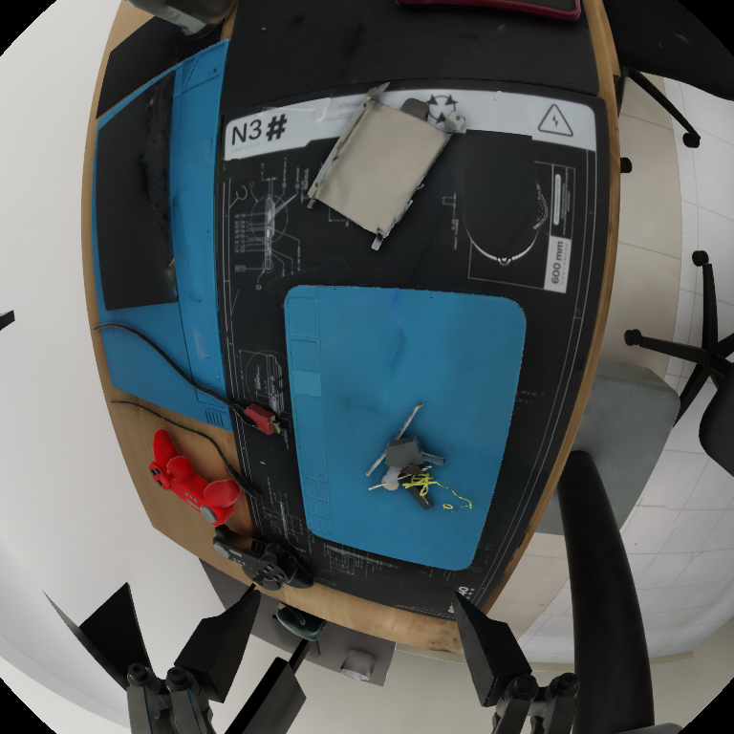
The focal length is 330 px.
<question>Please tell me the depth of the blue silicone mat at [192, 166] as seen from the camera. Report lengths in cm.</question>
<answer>27.1</answer>
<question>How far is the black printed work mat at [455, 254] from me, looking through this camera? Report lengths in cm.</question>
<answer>22.4</answer>
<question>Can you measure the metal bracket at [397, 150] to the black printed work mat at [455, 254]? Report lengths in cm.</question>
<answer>9.0</answer>
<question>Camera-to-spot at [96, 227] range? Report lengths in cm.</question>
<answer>35.6</answer>
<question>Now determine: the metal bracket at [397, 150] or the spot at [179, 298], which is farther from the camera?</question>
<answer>spot at [179, 298]</answer>
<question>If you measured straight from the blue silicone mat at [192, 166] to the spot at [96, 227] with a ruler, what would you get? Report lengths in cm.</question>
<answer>24.7</answer>
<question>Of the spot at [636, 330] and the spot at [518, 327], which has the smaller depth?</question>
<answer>spot at [518, 327]</answer>
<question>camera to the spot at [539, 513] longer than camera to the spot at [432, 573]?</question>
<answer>no</answer>
